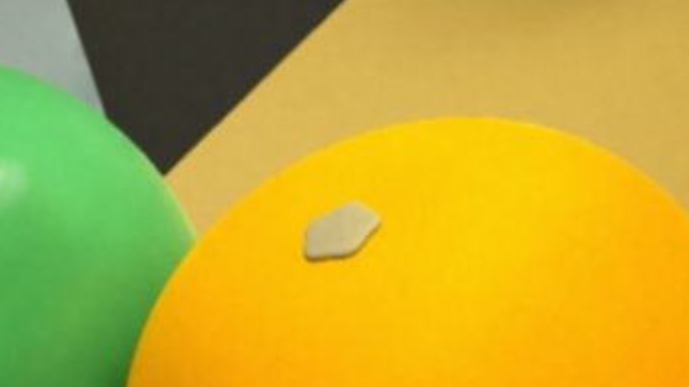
1. How much distance separates the camera from pixel (110, 354)?
A. 92.5 cm B. 52.9 cm C. 161.6 cm D. 30.3 cm
B. 52.9 cm
2. Pixel (74, 112) from pixel (504, 102), distance?
A. 56.2 cm B. 14.2 cm C. 28.3 cm D. 111.6 cm
B. 14.2 cm
3. Pixel (350, 250) is how far from the camera?
A. 50.0 cm B. 34.6 cm
A. 50.0 cm
4. please estimate depth for pixel (74, 112)
A. 100.1 cm B. 54.7 cm
B. 54.7 cm
